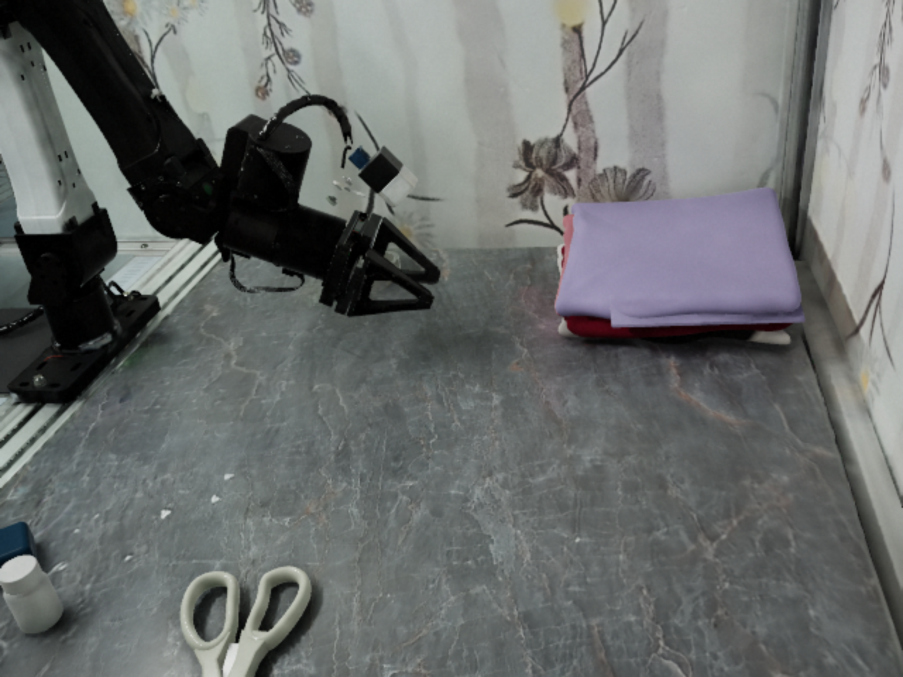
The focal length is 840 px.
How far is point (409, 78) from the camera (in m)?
1.049
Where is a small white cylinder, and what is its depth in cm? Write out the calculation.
Pixel: (27, 595)
Endpoints: (12, 558), (47, 628)
Size in the image = √((47 − 12)² + (628 − 558)²) = 78 px
True size ≈ 5.6 cm
Distance = focal length × true size ÷ size in the image = 840 × 5.6 ÷ 78 = 60.3 cm
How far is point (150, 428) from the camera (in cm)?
80.8
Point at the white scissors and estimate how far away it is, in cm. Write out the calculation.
Pixel: (216, 656)
Endpoints: (182, 627), (299, 619)
Size in the image = √((299 − 182)² + (627 − 619)²) = 117 px
True size ≈ 7.8 cm
Distance = focal length × true size ÷ size in the image = 840 × 7.8 ÷ 117 = 56.0 cm
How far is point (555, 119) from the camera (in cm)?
104.1
